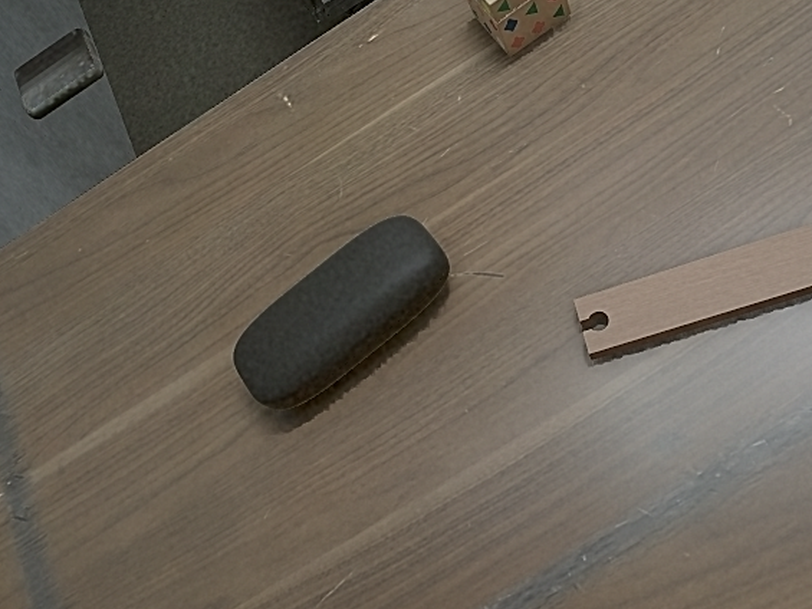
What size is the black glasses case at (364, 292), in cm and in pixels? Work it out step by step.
True size ≈ 15.7 cm
Endpoints: (246, 387), (433, 238)
Size in pixels = √((433 − 246)² + (387 − 238)²) = 239 px
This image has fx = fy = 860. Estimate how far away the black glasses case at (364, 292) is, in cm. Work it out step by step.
Depth = focal length × true size ÷ size in pixels = 860 × 15.7 ÷ 239 = 56.5 cm
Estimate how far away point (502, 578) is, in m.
0.506
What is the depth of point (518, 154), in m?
0.608
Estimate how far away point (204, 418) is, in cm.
60.8
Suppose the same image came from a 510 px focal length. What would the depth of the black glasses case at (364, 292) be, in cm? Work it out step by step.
Depth = focal length × true size ÷ size in pixels = 510 × 15.7 ÷ 239 = 33.5 cm
